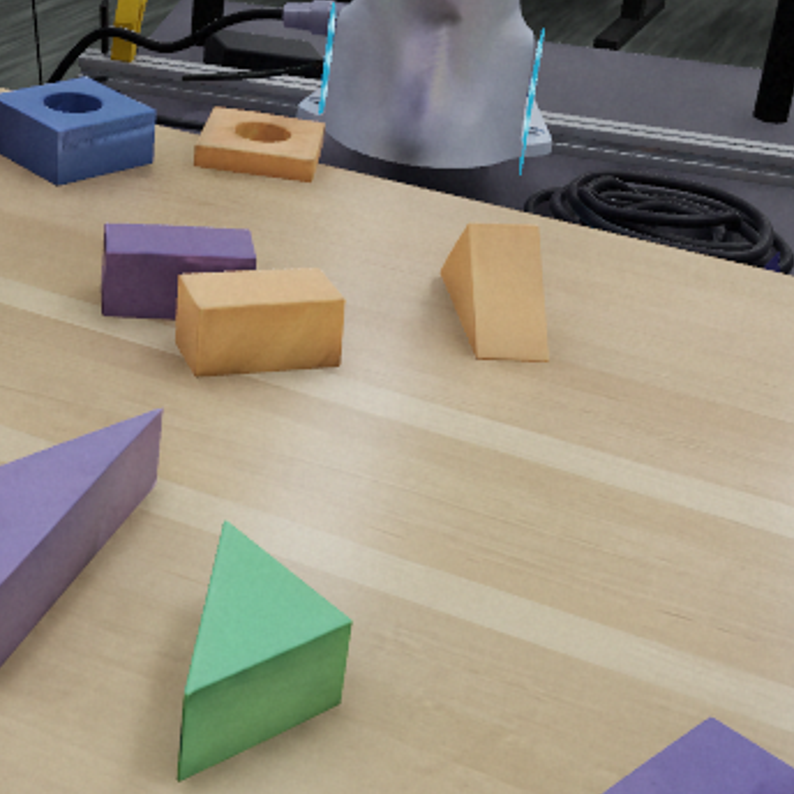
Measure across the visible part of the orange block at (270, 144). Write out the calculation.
True size ≈ 7.7 cm
Endpoints: (201, 135), (320, 152)
Size in pixels = √((320 - 201)² + (152 - 135)²) = 120 px
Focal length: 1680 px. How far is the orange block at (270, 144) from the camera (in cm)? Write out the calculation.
Depth = focal length × true size / size in pixels = 1680 × 7.7 / 120 = 107.8 cm
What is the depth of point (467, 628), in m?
0.648
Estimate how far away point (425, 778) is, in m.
0.571
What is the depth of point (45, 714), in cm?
58.9
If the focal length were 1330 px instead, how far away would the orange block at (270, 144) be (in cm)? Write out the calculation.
Depth = focal length × true size / size in pixels = 1330 × 7.7 / 120 = 85.3 cm
